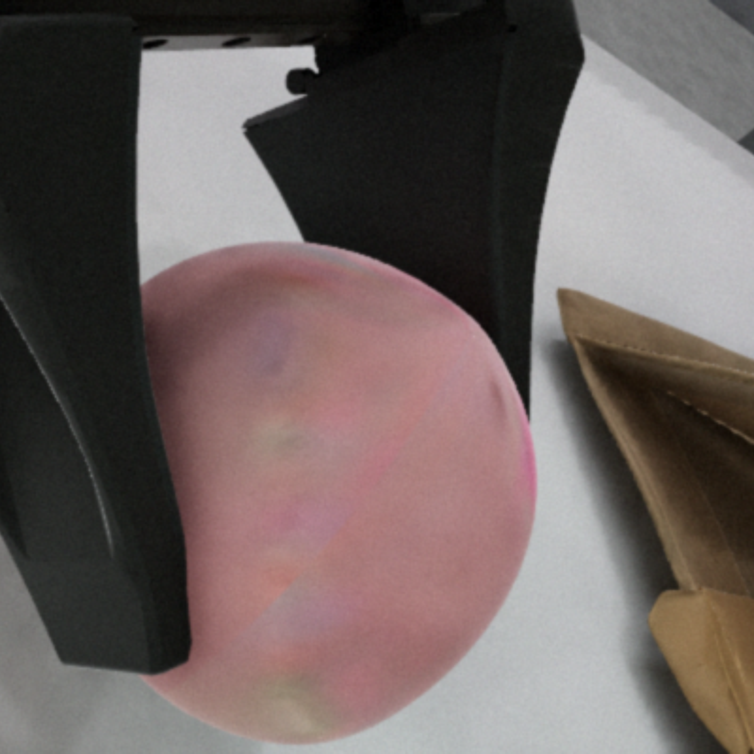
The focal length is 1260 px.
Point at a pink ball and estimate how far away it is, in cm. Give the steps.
Location: (372, 387)
Endpoints: (337, 738), (339, 249)
Span in the image = √((339 - 337)² + (738 - 249)²) = 489 px
Real span ≈ 6.1 cm
Distance = focal length × real span / span in the image = 1260 × 6.1 / 489 = 15.7 cm
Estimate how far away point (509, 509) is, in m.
0.155
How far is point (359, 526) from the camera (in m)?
0.141
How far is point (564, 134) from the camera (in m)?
0.411
